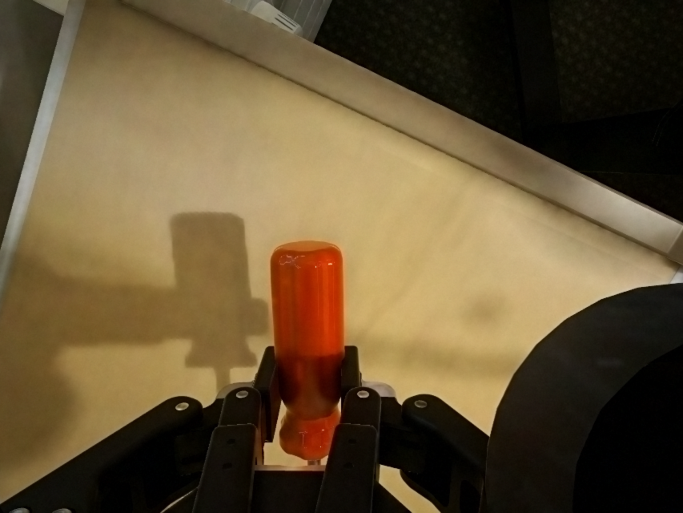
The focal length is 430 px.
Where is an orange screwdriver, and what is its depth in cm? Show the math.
Position in the image: (306, 419)
Edge pixels: (274, 353), (344, 352)
Size in pixels = √((344 − 274)² + (353 − 352)²) = 70 px
True size ≈ 2.7 cm
Distance from the camera = focal length × true size ÷ size in pixels = 430 × 2.7 ÷ 70 = 16.6 cm
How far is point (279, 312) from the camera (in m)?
0.160
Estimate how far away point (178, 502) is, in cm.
10.2
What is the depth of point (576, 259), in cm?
23.6
